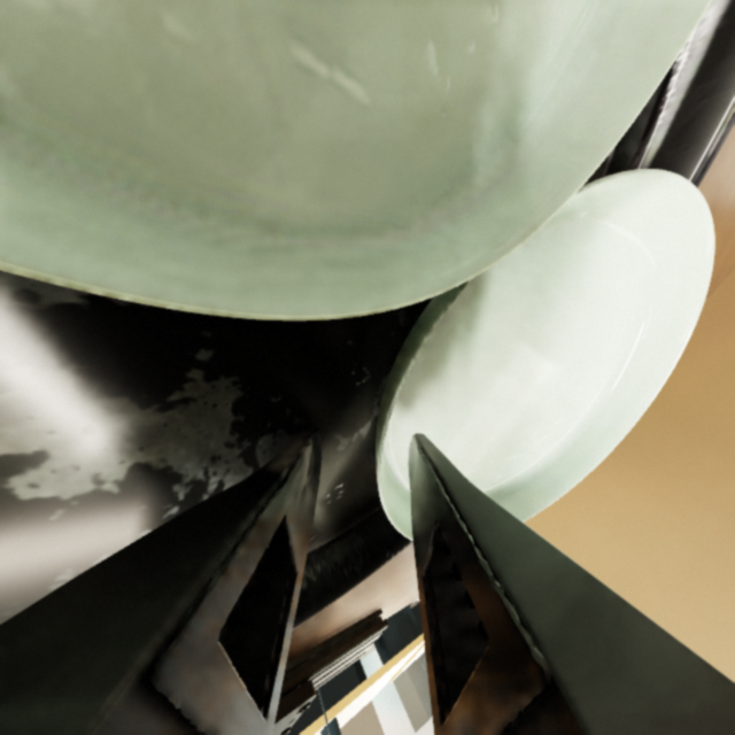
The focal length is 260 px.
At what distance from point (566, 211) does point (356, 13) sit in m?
0.090

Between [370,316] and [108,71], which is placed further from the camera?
[370,316]

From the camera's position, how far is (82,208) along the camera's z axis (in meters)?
0.036

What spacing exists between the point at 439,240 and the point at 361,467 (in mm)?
103

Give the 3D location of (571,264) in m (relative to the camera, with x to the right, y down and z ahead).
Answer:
(0.087, -0.044, 0.111)

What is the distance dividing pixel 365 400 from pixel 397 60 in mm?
90

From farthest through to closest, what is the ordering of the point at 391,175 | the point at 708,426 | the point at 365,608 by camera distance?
the point at 708,426
the point at 365,608
the point at 391,175

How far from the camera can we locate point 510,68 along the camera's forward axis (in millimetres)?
64

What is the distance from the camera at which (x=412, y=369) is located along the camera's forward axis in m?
0.104

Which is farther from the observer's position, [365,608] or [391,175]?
[365,608]

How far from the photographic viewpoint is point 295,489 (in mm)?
65

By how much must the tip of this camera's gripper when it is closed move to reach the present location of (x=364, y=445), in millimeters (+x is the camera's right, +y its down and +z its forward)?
(-1, 7, 22)

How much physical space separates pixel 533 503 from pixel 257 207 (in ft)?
0.713

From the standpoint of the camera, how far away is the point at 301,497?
0.070m

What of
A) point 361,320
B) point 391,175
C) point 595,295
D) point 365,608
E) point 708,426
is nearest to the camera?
point 391,175

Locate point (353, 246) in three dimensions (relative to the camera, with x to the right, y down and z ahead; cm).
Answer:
(-0.3, -2.9, 6.3)

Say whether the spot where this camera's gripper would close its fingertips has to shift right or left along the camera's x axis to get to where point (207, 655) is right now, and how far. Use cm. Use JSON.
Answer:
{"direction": "left", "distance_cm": 1.9}

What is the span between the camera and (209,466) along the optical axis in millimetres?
81

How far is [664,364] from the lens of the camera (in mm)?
151

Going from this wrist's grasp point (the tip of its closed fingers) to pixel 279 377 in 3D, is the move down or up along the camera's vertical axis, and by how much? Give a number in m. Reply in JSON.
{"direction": "up", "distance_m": 0.026}

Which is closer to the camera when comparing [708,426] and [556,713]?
[556,713]

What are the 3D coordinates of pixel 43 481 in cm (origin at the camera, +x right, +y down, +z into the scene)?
(-7.4, 2.6, 6.0)

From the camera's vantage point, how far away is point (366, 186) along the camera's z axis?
0.197 ft

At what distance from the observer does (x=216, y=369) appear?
67 mm

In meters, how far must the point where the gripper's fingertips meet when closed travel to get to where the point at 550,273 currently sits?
0.103

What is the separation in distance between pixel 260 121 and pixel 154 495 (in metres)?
0.096

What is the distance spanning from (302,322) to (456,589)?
0.083 meters
